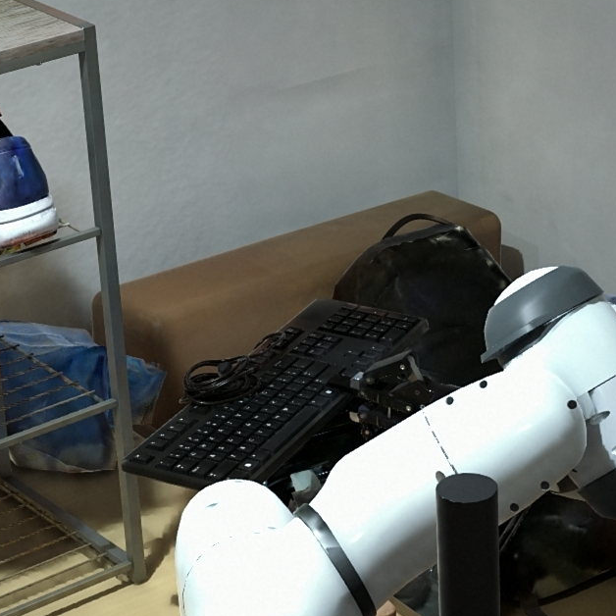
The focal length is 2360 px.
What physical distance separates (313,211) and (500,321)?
4.782ft

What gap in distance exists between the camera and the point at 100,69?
3.090 metres

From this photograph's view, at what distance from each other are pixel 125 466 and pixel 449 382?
762mm

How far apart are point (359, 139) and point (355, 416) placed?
915mm

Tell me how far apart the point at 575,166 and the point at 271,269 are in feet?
1.473

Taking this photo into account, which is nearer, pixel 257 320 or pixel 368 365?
pixel 368 365

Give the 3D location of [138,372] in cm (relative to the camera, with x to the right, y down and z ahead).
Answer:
(-20.5, 7.8, 286.6)

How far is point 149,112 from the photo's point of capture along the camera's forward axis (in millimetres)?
3154

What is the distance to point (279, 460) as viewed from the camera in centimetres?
239.3

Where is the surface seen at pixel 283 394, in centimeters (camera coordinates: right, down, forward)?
(-2.6, 9.2, 251.0)

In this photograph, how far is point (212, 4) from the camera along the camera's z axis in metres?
3.154

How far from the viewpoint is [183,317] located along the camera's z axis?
304.7 cm

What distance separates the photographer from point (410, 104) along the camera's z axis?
3.399 meters

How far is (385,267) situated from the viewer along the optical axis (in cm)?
306.0

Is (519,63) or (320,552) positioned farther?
(519,63)

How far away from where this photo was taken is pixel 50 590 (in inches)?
101.41

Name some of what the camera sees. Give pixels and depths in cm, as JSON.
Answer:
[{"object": "black keyboard", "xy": [260, 421], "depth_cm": 245.7}, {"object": "metal shoe rack", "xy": [31, 29], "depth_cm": 231.5}]
